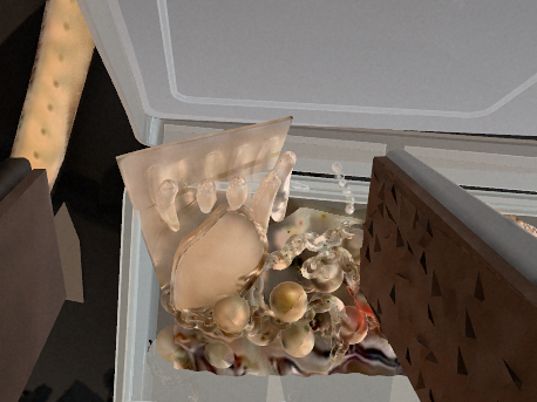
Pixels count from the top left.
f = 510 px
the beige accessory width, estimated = 3.7 centimeters
